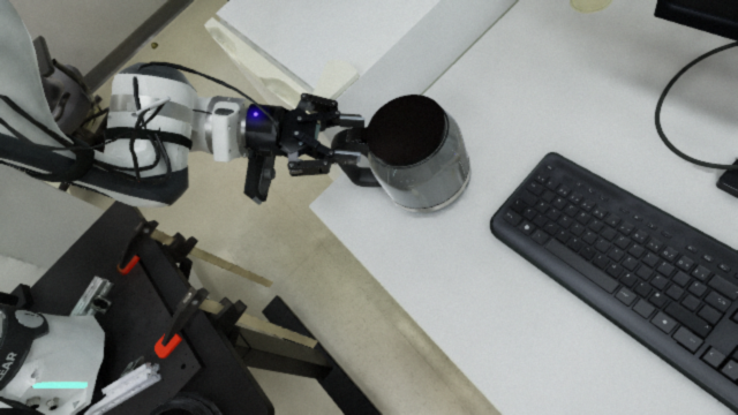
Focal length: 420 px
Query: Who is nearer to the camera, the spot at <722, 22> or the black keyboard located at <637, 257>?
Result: spot at <722, 22>
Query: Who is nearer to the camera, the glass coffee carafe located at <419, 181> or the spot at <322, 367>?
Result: glass coffee carafe located at <419, 181>
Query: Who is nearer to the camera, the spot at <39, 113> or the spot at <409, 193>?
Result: spot at <39, 113>
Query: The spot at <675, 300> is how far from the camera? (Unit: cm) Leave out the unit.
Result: 52
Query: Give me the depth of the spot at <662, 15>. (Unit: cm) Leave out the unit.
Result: 51
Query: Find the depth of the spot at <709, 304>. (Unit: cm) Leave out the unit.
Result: 50
